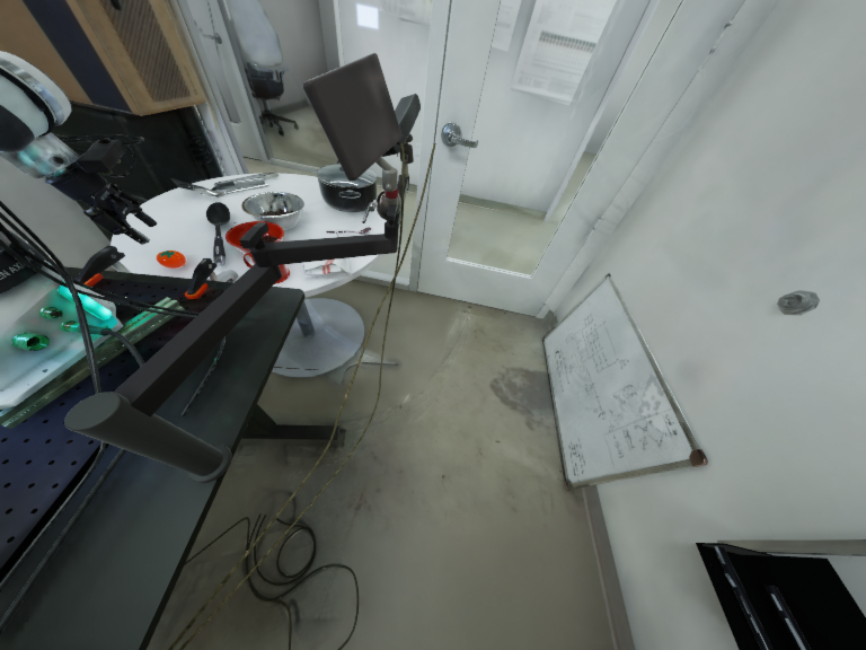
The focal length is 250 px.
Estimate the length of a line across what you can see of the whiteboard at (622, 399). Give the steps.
Real size ≈ 90.9 cm
Edges: (601, 280), (636, 477)
Size in pixels = √((636 - 601)² + (477 - 280)²) = 200 px
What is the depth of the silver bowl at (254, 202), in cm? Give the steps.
Real size ≈ 19.3 cm
Edges: (247, 198), (299, 215)
Size in pixels = √((299 - 247)² + (215 - 198)²) = 55 px
Distance = focal length × real size / size in pixels = 250 × 19.3 / 55 = 87.7 cm
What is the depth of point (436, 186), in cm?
132.3
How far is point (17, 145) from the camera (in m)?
0.41
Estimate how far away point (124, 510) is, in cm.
31.6
